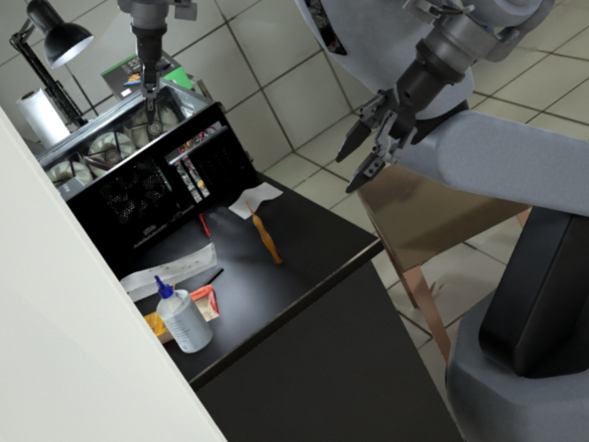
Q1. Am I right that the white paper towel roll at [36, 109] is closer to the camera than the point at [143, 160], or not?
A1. No.

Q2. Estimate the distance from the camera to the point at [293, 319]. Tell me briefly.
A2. It's about 1.59 m away.

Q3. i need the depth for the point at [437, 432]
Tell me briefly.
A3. About 1.81 m.

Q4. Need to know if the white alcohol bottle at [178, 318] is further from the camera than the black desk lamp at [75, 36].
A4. No.

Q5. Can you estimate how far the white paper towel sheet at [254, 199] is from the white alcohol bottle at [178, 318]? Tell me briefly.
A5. Close to 0.44 m.

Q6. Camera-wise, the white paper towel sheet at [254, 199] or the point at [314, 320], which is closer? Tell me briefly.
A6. Going with the point at [314, 320].

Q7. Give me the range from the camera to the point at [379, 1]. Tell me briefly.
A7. Estimated at 1.42 m.

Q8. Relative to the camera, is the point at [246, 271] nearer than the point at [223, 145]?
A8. Yes.

